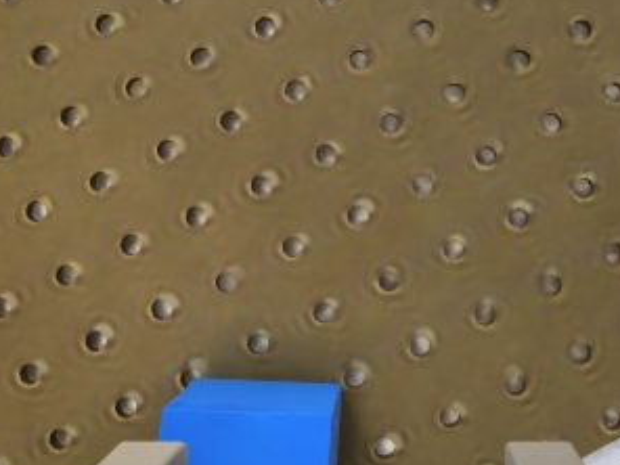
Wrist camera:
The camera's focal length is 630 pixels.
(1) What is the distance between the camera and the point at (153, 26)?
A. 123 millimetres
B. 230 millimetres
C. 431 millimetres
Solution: B
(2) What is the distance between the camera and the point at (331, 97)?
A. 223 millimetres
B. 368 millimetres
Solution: A
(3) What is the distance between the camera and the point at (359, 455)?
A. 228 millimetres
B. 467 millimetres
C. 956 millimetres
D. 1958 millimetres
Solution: A
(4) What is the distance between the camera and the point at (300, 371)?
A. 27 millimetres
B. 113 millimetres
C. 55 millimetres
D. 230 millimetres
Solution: D
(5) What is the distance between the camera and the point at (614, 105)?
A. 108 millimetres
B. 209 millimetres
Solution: B
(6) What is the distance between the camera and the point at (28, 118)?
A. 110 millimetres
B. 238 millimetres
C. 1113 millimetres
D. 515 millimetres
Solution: B
